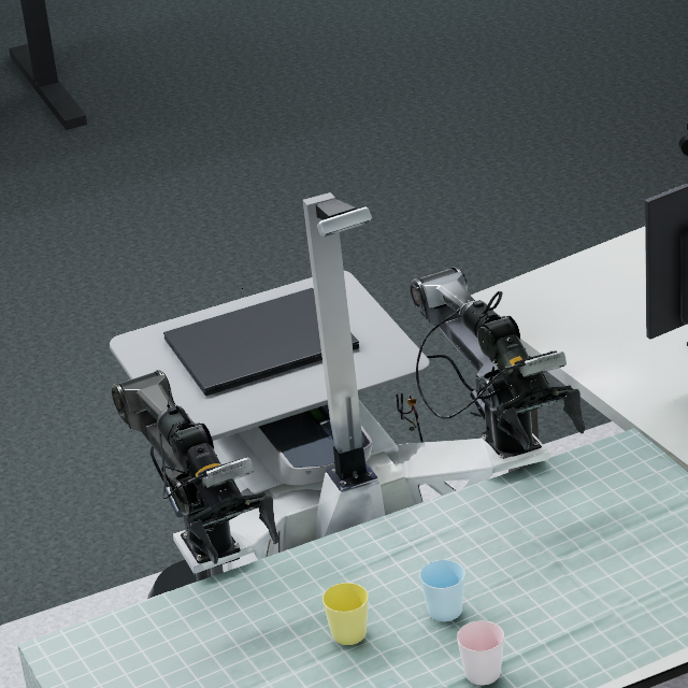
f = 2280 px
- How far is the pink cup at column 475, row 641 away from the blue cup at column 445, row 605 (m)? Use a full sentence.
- distance from the pink cup at column 475, row 641 to the blue cup at column 445, row 605 is roughly 0.11 m
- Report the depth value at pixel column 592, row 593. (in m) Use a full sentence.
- In camera coordinates, pixel column 592, row 593 has a depth of 3.85 m.
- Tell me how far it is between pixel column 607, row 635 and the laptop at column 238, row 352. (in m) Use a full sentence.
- Going straight from pixel column 607, row 635 to the laptop at column 238, row 352 covers 1.01 m.
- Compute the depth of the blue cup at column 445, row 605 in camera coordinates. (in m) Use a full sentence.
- The camera depth at the blue cup at column 445, row 605 is 3.79 m.
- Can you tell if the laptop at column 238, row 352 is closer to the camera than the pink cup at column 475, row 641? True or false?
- False.
